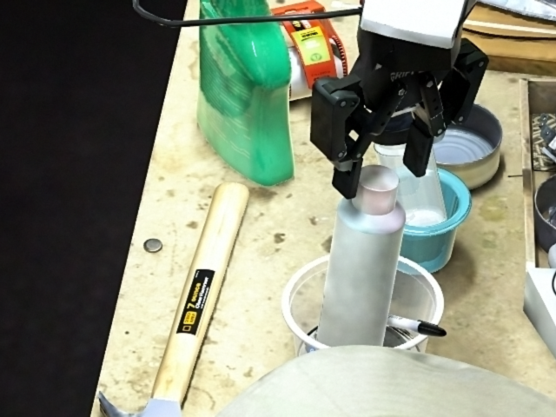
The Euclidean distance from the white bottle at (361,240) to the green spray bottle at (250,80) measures 0.8 feet.
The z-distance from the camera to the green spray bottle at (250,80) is 6.7 feet.
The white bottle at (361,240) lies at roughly 6.1 feet from the camera.
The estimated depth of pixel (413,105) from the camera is 5.9 feet.
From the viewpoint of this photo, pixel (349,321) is 6.2 feet away.
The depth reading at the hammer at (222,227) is 6.7 feet.
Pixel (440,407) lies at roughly 5.9 feet from the camera.
